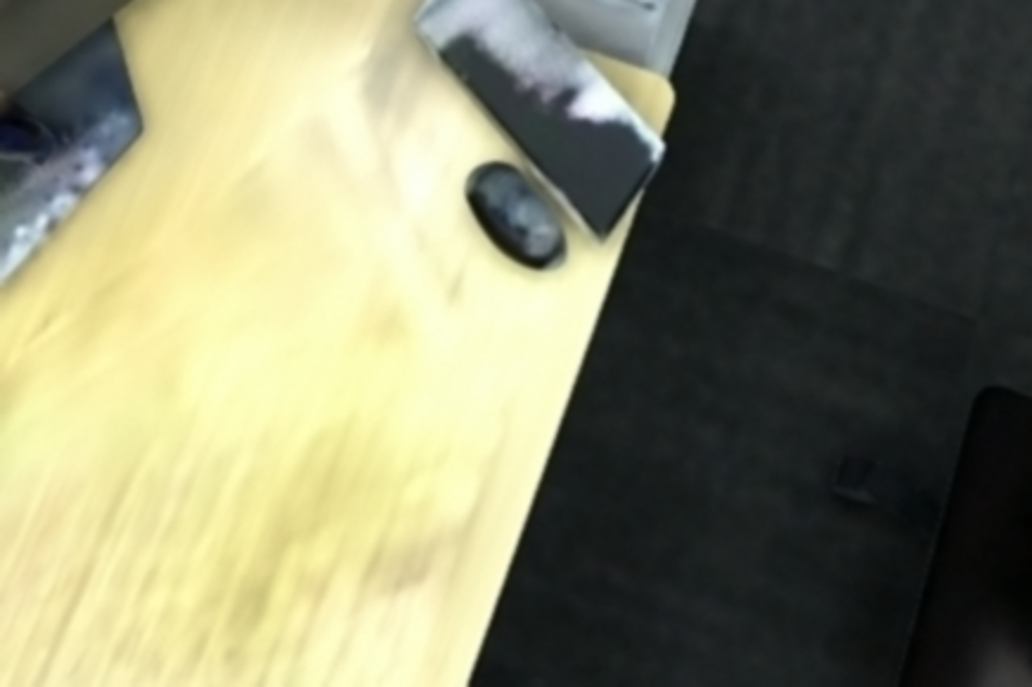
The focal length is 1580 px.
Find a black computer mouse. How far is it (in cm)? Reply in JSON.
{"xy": [491, 200], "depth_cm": 126.5}
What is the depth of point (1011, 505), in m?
1.729
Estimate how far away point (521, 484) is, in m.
1.232
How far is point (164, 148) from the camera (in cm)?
128.3
